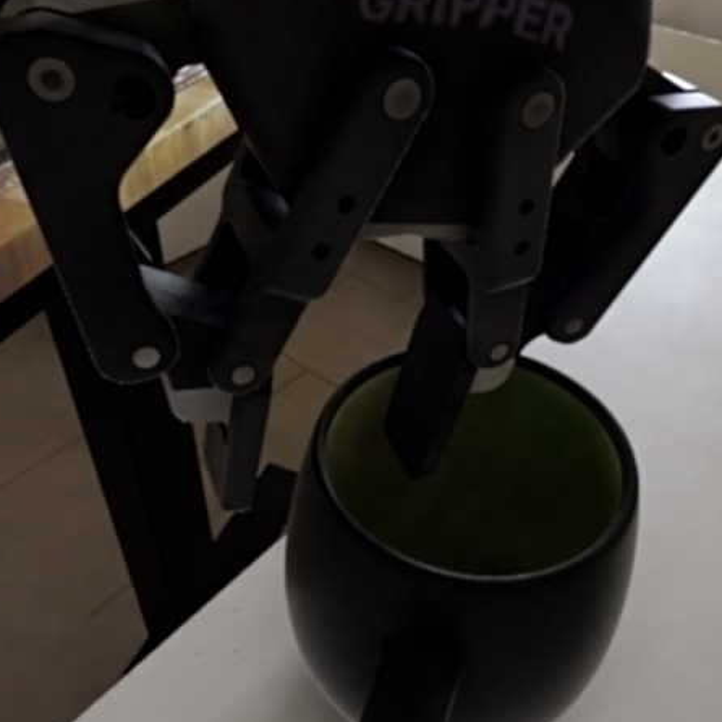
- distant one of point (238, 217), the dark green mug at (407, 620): The dark green mug at (407, 620).
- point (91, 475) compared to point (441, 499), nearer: Point (441, 499).
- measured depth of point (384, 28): 4 inches.
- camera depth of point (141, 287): 5 inches.
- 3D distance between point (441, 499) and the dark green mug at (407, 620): 4 inches.
